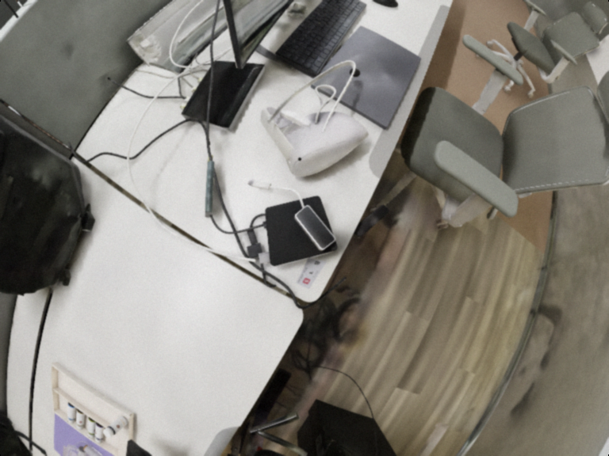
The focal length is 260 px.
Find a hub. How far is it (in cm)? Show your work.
Pixel: (314, 225)
Endpoints: (300, 210), (328, 245)
Size in the image = sqrt((328 - 300)**2 + (245 - 210)**2) = 45 px
Physical size ~ 7.8 cm
Distance = focal length * physical size / size in the image = 260 * 7.8 / 45 = 45.1 cm
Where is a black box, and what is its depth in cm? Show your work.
Pixel: (286, 234)
Endpoints: (281, 204), (295, 261)
Size in the image = sqrt((295 - 281)**2 + (261 - 204)**2) = 59 px
Physical size ~ 10.7 cm
Distance = focal length * physical size / size in the image = 260 * 10.7 / 59 = 47.2 cm
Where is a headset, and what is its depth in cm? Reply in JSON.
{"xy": [297, 145], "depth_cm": 47.3}
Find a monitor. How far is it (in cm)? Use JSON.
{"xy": [250, 28], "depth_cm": 42.0}
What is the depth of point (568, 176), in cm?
49.2
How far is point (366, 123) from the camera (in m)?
0.571
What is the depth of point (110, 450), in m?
0.369
